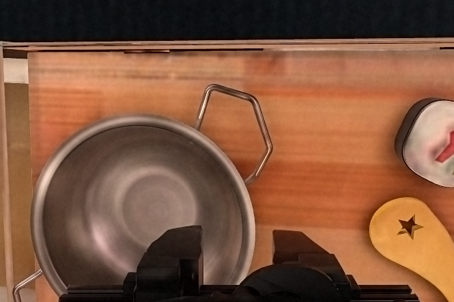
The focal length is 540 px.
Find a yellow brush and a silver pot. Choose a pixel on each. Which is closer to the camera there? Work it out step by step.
Yellow brush: at (432, 243), depth ≈ 22.9 cm
Silver pot: at (108, 219), depth ≈ 25.2 cm
Compare the depths: 22.9 < 25.2
Closer: yellow brush
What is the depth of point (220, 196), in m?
0.241
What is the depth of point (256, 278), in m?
0.138
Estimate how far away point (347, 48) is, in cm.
30.3
